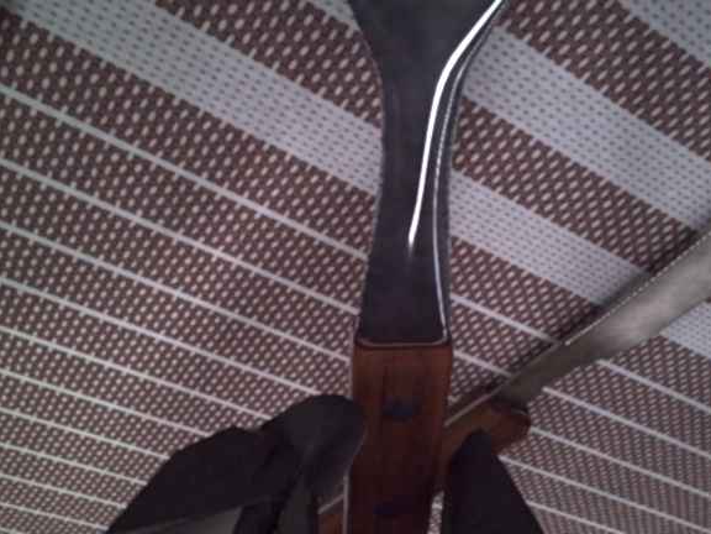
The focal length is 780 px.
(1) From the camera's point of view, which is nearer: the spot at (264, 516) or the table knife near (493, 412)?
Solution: spot at (264, 516)
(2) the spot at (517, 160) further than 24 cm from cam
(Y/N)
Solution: N
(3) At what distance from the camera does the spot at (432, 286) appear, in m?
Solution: 0.090
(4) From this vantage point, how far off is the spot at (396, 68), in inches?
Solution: 2.8
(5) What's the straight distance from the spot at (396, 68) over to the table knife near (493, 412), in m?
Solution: 0.101
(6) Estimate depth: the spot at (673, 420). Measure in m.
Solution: 0.178
